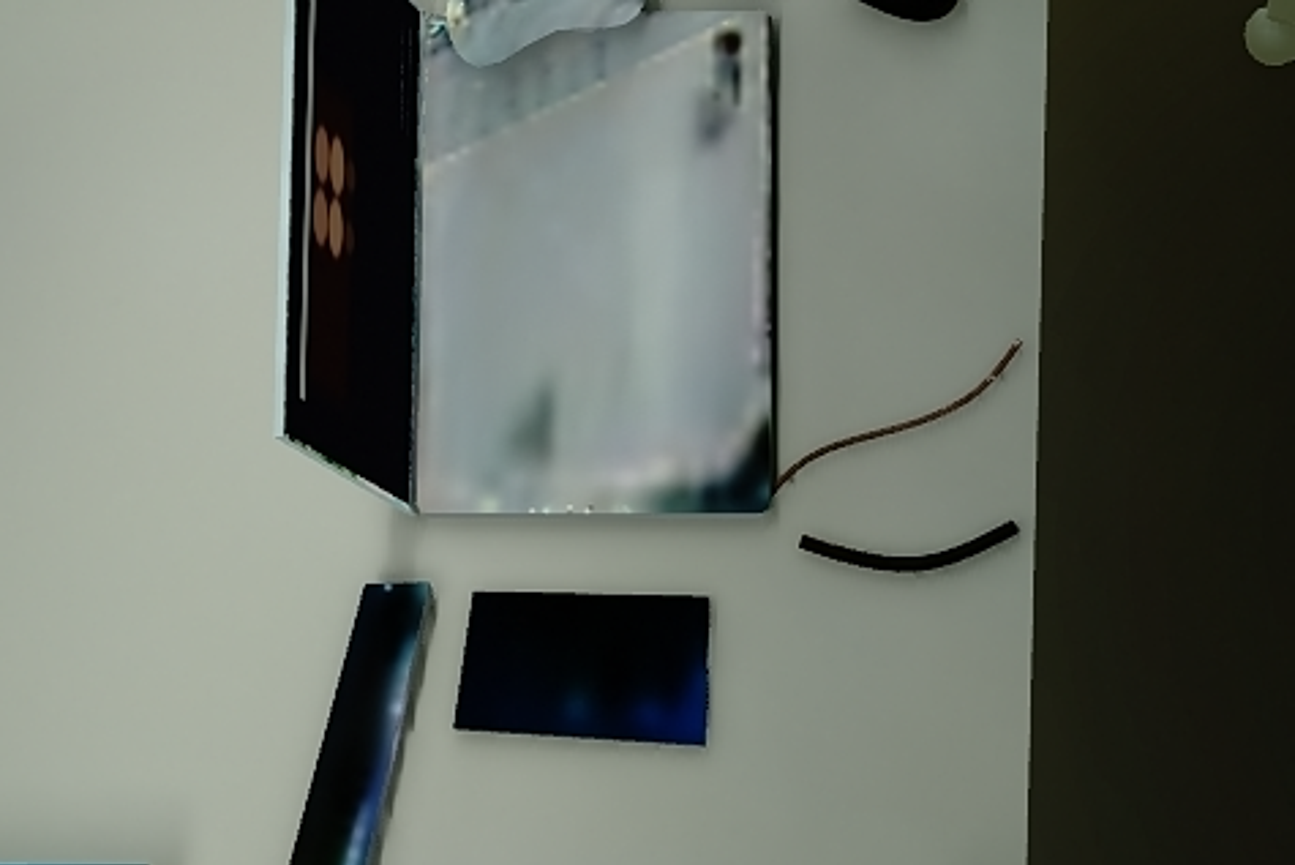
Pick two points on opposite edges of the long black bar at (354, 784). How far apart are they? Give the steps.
Actual span ≈ 5.0 cm
Endpoints: (313, 773), (386, 793)
Span in pixels = √((386 − 313)² + (793 − 773)²) = 76 px
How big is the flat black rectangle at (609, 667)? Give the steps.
Actual span ≈ 16.1 cm
Endpoints: (463, 662), (706, 671)
Span in pixels = √((706 − 463)² + (671 − 662)²) = 243 px
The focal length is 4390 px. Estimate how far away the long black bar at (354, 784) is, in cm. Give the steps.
Depth = focal length × actual span / span in pixels = 4390 × 5.0 / 76 = 288.8 cm
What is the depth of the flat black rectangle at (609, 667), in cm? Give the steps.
Depth = focal length × actual span / span in pixels = 4390 × 16.1 / 243 = 290.9 cm
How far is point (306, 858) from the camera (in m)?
2.885
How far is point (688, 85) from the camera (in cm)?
297.9
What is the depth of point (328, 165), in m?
2.809
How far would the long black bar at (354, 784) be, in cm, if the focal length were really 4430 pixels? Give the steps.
Depth = focal length × actual span / span in pixels = 4430 × 5.0 / 76 = 291.4 cm
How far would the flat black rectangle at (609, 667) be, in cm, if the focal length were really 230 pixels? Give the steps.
Depth = focal length × actual span / span in pixels = 230 × 16.1 / 243 = 15.2 cm
